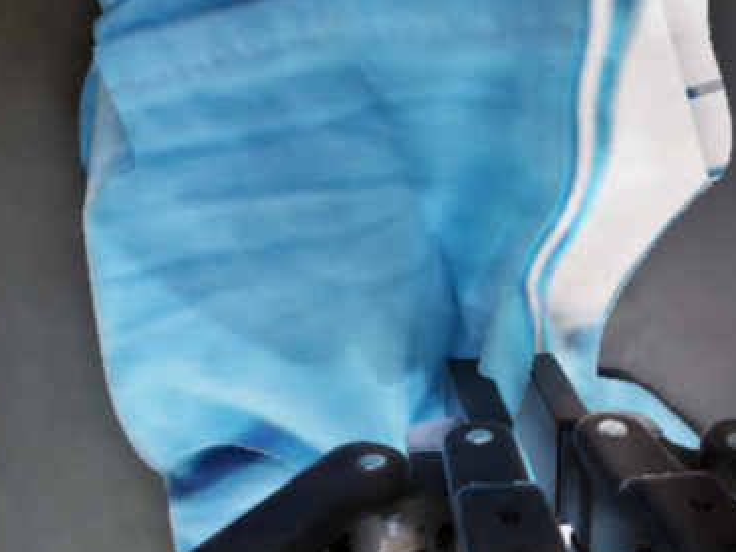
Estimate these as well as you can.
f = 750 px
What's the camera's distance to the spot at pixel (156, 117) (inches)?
5.9 in.

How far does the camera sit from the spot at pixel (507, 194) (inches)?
6.0 in.

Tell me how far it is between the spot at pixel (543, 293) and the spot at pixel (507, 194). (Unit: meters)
0.022 m.

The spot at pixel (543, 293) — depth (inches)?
6.2 in.

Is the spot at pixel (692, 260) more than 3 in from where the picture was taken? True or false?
True.

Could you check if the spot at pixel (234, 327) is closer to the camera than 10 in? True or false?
True.

